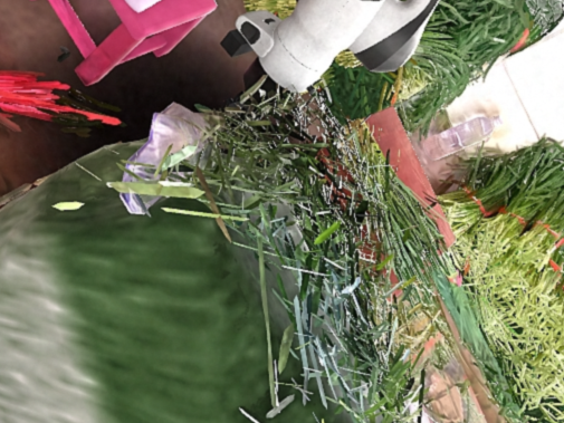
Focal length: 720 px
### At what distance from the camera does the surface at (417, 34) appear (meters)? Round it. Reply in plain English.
Looks like 0.98 metres.

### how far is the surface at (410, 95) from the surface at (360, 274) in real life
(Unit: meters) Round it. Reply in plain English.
It comes to 1.05 metres.

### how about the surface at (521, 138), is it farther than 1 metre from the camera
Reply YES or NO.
YES.

